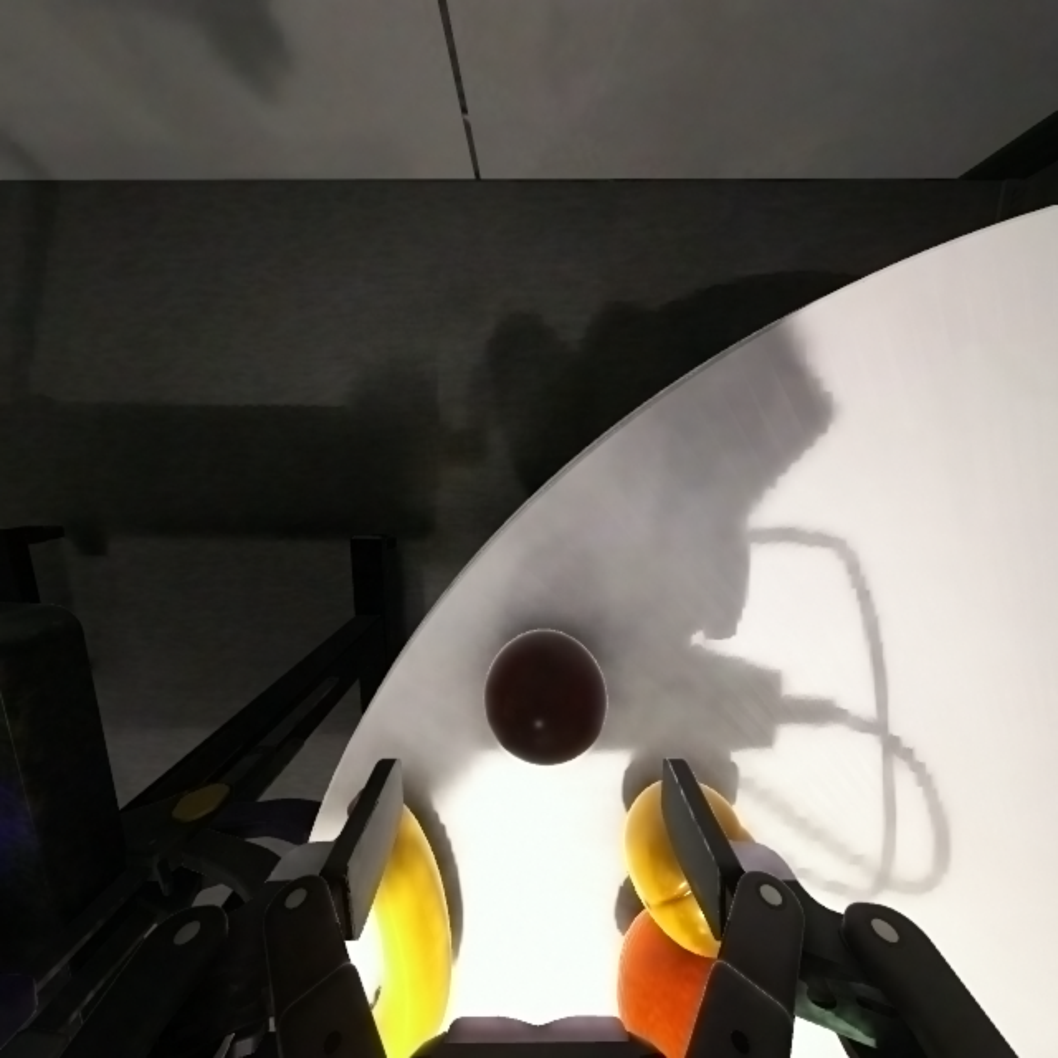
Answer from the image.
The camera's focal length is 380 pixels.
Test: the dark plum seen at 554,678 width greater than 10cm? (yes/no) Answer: no
